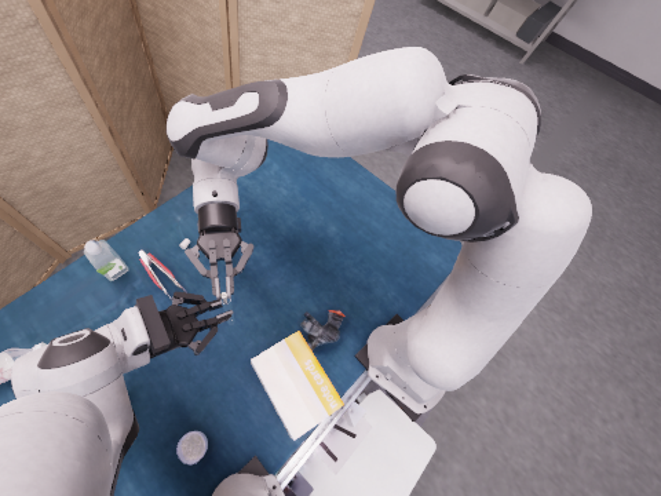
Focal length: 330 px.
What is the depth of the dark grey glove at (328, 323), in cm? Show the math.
Actual size ~ 10.3 cm
Edge pixels: (307, 332), (342, 319)
Size in pixels = sqrt((342 - 307)**2 + (332 - 319)**2) = 37 px
Distance = focal length * actual size / size in pixels = 330 * 10.3 / 37 = 91.9 cm
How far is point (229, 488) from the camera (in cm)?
65.9
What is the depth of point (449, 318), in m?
0.48
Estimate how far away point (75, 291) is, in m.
0.86
